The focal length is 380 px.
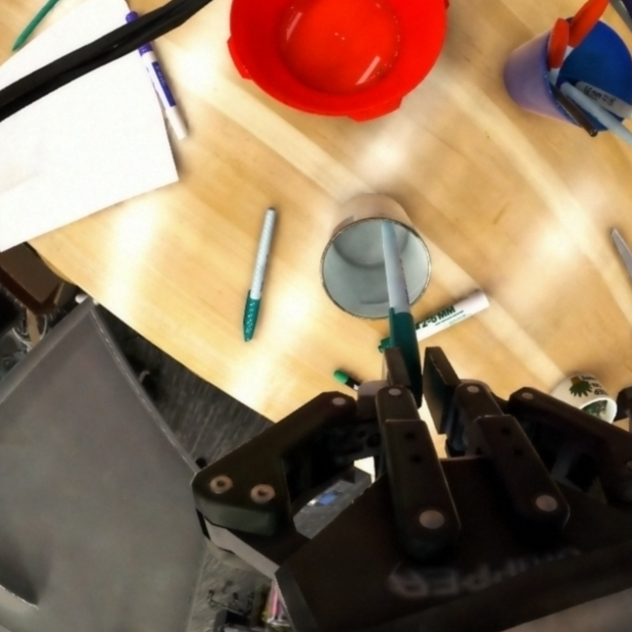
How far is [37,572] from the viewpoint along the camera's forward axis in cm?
70.7

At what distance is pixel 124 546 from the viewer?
1084mm

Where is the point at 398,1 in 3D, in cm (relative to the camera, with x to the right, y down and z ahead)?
(6.0, -23.8, 21.5)

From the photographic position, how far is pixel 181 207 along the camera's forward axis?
335 millimetres

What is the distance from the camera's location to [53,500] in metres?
0.875

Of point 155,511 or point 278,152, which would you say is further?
point 155,511

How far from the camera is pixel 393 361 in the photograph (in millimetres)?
146

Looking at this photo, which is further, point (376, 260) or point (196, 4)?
point (376, 260)

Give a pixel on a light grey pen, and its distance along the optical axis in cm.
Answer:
[611,102], 16.2 cm

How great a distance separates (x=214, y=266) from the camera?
1.191 feet

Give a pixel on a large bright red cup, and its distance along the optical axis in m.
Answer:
(289, 11), 0.238 m

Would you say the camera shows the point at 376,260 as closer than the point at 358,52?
No

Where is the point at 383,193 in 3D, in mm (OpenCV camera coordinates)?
(58, -106, 315)

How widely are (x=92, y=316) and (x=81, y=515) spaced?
27.98 inches

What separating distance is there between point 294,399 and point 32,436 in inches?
37.83

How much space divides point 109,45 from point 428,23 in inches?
8.41

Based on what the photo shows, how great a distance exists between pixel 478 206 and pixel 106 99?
36.3 centimetres

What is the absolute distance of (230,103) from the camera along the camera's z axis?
0.285 metres

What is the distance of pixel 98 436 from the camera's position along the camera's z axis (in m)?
1.157
